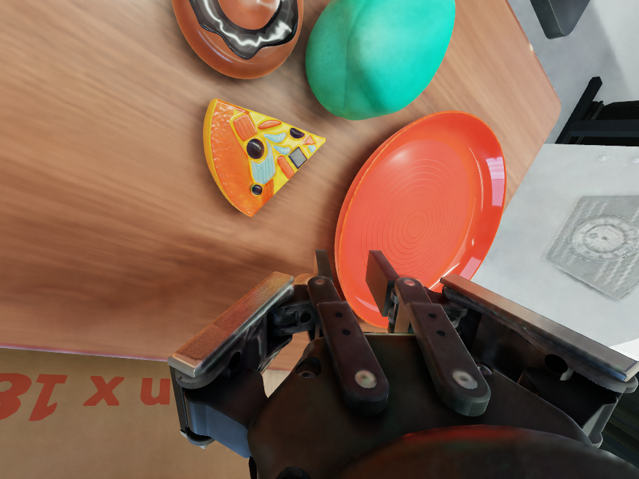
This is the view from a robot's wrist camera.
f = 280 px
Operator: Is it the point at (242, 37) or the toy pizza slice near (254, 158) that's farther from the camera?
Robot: Probably the toy pizza slice near (254, 158).
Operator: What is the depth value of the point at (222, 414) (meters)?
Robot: About 0.075 meters from the camera.
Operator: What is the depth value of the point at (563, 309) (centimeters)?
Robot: Close to 40.5 centimeters.
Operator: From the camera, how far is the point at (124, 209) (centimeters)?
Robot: 14.2 centimeters, roughly.
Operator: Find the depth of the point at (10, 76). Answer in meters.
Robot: Its depth is about 0.106 meters.
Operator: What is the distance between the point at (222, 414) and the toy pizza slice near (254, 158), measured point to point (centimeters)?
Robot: My estimate is 12.1 centimeters.
